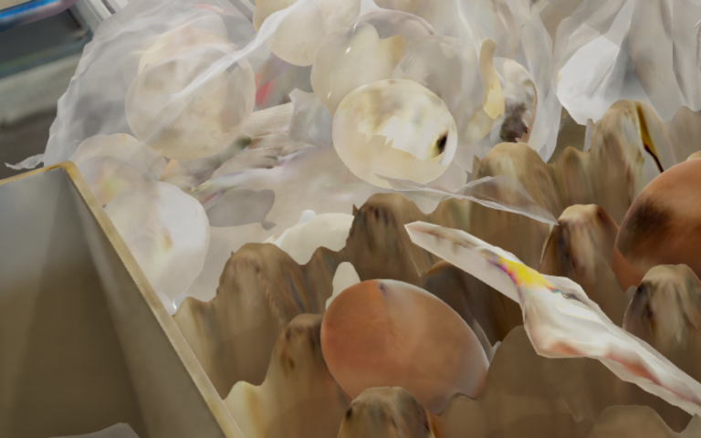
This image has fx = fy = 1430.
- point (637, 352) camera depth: 35 centimeters
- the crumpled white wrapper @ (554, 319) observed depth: 35 centimeters
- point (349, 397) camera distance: 43 centimeters
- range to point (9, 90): 68 centimeters
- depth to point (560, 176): 51 centimeters
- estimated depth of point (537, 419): 40 centimeters
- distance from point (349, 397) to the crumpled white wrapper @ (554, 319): 9 centimeters
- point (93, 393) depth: 39 centimeters
